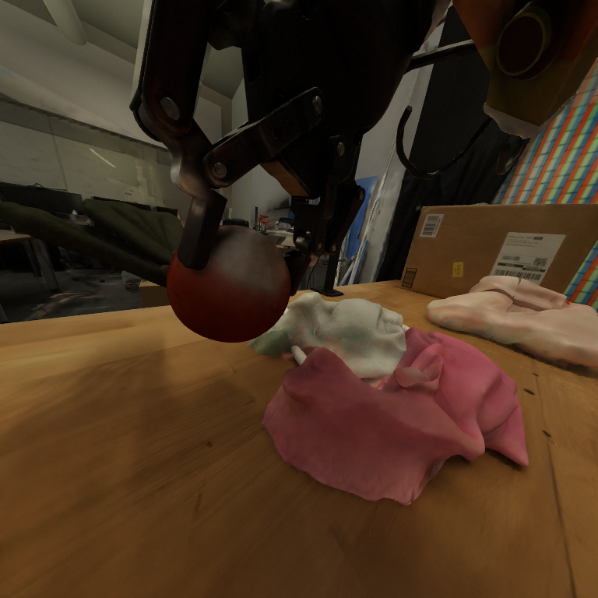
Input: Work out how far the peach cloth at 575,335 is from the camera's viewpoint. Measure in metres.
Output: 0.280 m.
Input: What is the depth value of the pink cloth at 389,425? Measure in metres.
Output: 0.109 m.
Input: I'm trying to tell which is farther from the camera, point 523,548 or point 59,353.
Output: Point 59,353.
